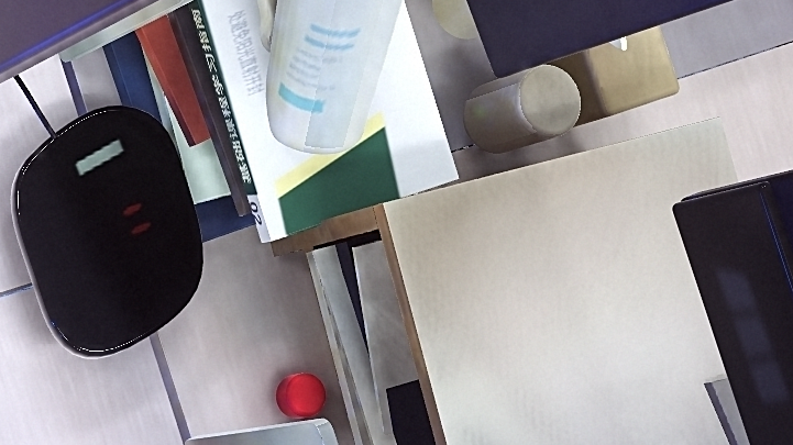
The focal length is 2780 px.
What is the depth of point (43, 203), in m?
1.330
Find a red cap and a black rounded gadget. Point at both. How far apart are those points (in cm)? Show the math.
Red cap: at (296, 389), depth ~ 138.3 cm
Black rounded gadget: at (124, 247), depth ~ 133.8 cm
Offset in the image plane ~ 11.1 cm
Depth offset = 138.3 - 133.8 = 4.5 cm
Distance = sqrt(offset in the image plane**2 + depth offset**2) = sqrt(11.1**2 + 4.5**2) = 12.0 cm
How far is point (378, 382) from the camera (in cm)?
133.8
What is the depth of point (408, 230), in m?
1.298
